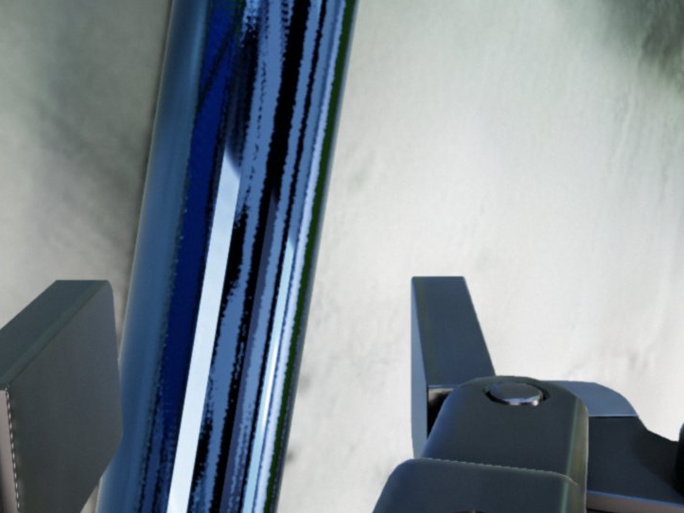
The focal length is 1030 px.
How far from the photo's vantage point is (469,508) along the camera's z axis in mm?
57

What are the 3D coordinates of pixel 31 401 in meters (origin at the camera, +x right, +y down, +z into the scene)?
(-0.030, 0.014, 0.099)

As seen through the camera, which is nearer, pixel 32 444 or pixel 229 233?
pixel 32 444

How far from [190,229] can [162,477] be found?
0.052 metres

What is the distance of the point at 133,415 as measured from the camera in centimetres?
22.0

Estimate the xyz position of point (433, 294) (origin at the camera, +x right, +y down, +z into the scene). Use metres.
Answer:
(0.011, 0.004, 0.119)

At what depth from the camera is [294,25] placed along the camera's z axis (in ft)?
0.698

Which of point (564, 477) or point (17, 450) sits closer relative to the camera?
point (564, 477)

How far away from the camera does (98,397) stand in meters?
0.122

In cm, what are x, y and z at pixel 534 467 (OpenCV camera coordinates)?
(1.3, 1.4, 7.0)

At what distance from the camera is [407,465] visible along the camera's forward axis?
2.44 inches

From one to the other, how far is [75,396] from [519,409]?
0.177 feet

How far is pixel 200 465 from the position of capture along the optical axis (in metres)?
0.217

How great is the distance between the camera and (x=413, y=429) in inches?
4.88

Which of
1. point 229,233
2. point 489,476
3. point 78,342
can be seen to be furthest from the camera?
point 229,233

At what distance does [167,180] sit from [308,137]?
0.102ft

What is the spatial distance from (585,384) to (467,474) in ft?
0.135

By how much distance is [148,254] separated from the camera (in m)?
0.221

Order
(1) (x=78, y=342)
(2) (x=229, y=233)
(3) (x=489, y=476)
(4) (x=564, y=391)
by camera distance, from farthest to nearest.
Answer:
1. (2) (x=229, y=233)
2. (1) (x=78, y=342)
3. (4) (x=564, y=391)
4. (3) (x=489, y=476)

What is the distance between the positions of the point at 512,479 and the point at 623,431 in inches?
1.27

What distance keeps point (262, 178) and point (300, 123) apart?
14 mm

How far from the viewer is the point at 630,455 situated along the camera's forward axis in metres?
0.084
